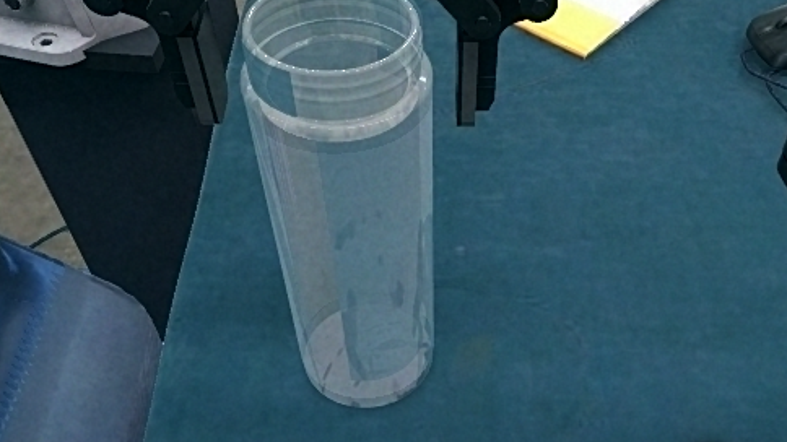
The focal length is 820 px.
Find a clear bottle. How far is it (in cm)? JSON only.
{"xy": [343, 127], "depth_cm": 27.1}
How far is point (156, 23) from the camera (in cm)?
26.3
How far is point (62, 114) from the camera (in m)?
0.62
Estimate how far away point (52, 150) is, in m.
0.65
